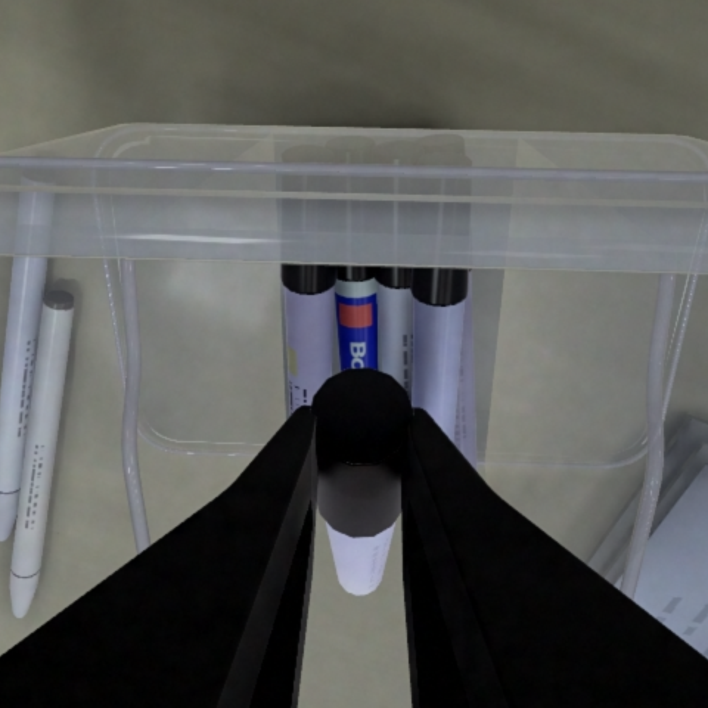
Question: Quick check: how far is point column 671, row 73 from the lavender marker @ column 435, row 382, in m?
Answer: 0.124

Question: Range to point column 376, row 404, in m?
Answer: 0.112

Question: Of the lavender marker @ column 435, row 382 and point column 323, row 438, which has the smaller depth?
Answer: point column 323, row 438

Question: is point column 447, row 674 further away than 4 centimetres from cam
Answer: yes

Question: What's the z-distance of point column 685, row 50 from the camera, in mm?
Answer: 222

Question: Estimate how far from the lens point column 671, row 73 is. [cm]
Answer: 22.6

